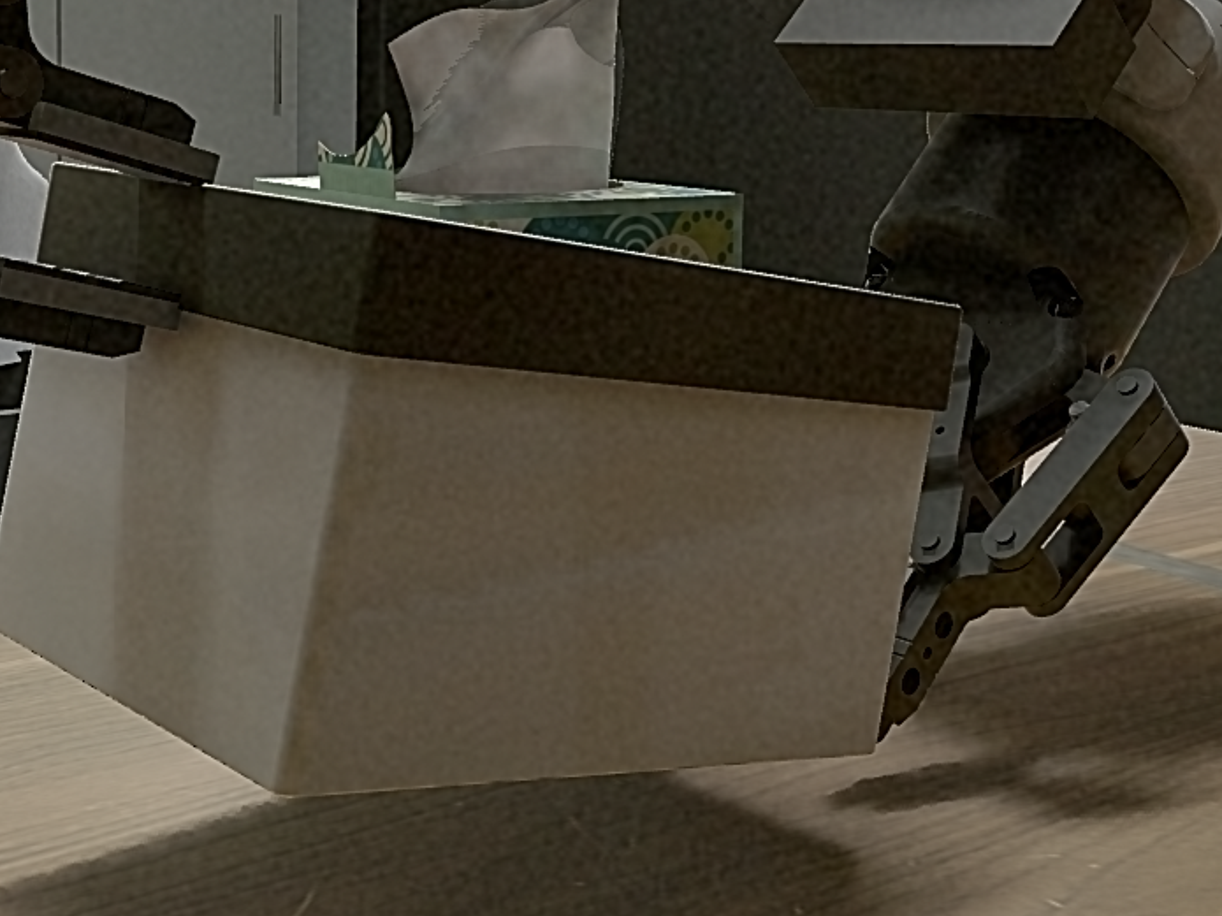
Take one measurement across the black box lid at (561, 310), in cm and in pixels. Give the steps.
True size ≈ 19.1 cm
Edge pixels: (40, 231), (952, 371)
Size in pixels = √((952 − 40)² + (371 − 231)²) = 923 px
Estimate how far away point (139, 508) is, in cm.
34.1
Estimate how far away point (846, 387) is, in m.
0.38
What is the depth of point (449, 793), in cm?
43.0
